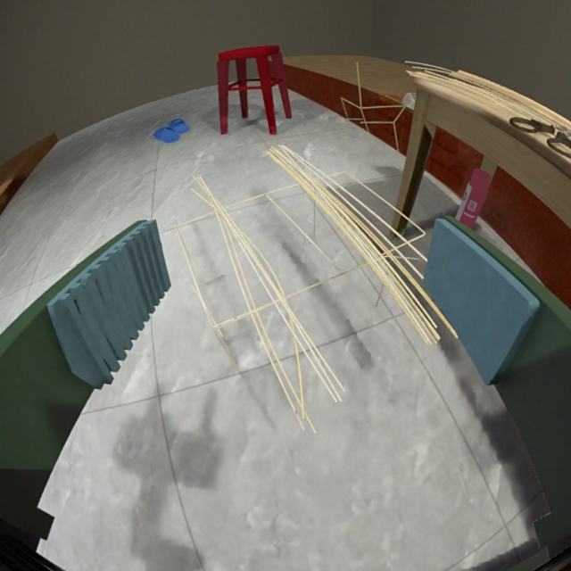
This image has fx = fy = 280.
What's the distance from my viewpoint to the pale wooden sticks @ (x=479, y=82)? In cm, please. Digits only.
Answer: 44.3
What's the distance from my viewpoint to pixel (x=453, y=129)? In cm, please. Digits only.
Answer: 40.6
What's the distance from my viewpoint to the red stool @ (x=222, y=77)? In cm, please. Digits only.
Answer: 107.1
